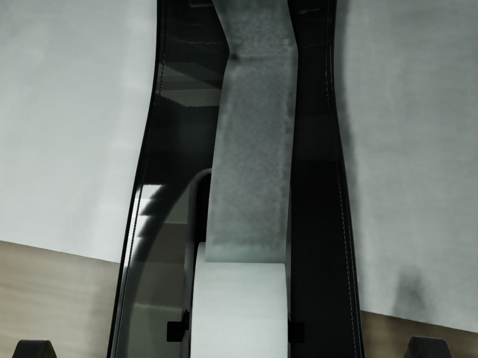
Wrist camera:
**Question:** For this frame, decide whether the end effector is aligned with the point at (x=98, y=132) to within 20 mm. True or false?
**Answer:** false

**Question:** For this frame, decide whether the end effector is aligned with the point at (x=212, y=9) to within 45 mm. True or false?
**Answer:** false

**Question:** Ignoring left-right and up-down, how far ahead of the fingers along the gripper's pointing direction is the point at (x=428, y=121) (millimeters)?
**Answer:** It's 66 mm.

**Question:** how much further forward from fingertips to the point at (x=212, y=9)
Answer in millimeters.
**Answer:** Still 43 mm.

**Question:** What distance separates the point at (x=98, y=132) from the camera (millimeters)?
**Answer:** It's 171 mm away.

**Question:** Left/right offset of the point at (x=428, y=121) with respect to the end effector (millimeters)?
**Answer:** Approximately 68 mm right.

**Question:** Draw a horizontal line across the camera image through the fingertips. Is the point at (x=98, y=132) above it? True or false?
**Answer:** True.

